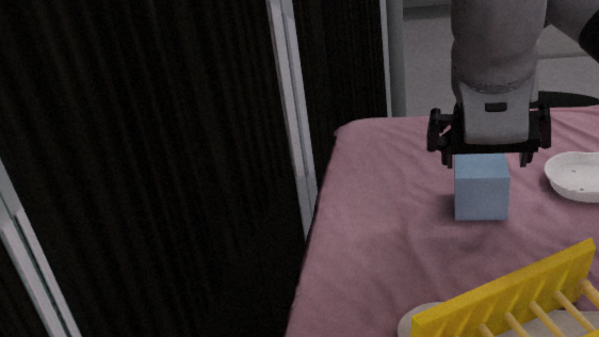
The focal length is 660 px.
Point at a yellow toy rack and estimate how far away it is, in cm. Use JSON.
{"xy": [436, 324], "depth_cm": 64.7}
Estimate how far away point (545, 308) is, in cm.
72.7
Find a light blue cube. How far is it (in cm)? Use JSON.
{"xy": [489, 181], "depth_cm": 86.4}
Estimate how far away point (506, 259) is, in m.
0.83
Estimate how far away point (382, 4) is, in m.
2.03
